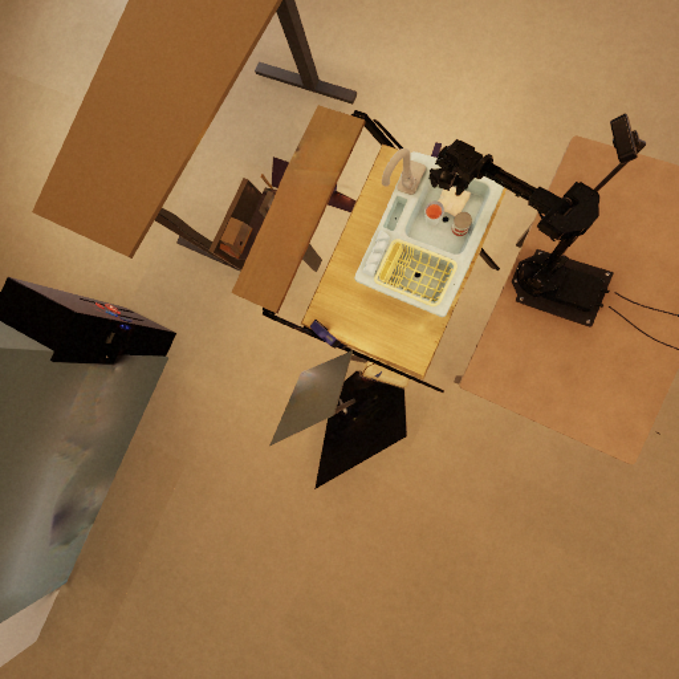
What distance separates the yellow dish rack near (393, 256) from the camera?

Around 1.036 metres.

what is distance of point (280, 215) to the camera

Around 1.088 metres.

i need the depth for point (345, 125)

Around 1.075 metres.

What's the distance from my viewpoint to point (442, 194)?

Around 1.049 metres.

